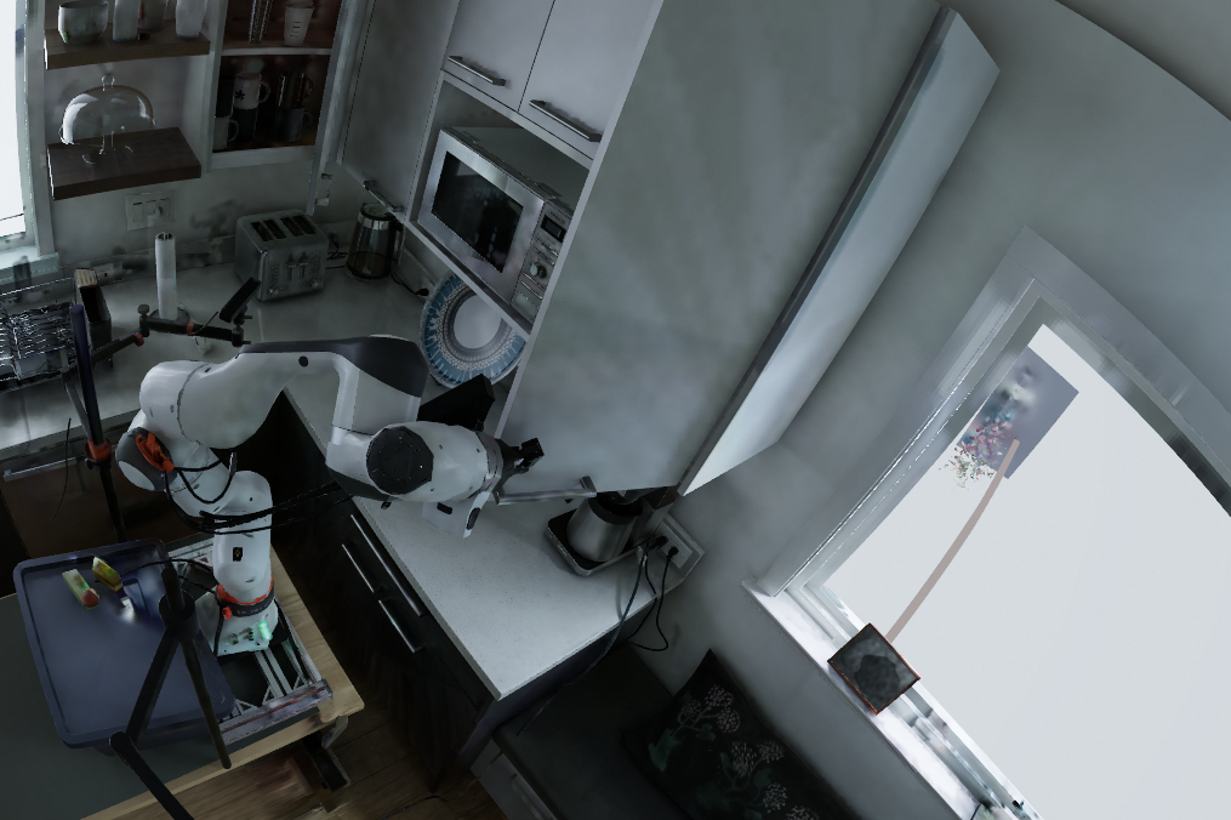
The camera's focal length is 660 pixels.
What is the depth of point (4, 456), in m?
1.32
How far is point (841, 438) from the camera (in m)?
1.30
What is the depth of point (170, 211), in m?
1.85
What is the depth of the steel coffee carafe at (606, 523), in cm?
158.8
